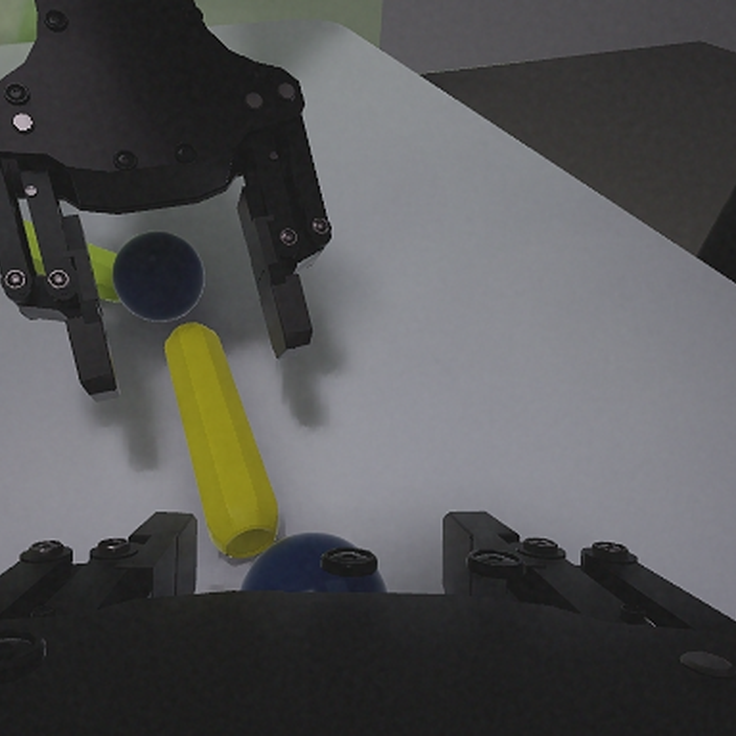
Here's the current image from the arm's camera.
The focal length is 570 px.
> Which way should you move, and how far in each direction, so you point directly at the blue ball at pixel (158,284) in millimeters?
The horizontal and vertical correction to target the blue ball at pixel (158,284) is 54 millimeters to the left and 67 millimeters up.
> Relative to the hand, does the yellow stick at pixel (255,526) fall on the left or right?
The yellow stick at pixel (255,526) is positioned to the gripper's left.
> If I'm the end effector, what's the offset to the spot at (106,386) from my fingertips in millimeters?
Along the gripper's own axes, the spot at (106,386) is offset from the fingertips by 52 millimeters to the left, 33 millimeters up and 27 millimeters forward.
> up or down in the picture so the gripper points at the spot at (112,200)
Per the wrist feed, pointing the jaws at the spot at (112,200) needs a move up.
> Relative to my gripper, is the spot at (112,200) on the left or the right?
To line up with the spot at (112,200), the gripper must shift left.
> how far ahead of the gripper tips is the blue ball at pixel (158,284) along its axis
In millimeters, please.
Projected onto the approach axis, the distance from the fingertips to the blue ball at pixel (158,284) comes to 85 millimeters.
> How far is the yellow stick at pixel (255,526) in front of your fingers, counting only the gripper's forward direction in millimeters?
The axial distance from the jaws to the yellow stick at pixel (255,526) is 25 millimeters.
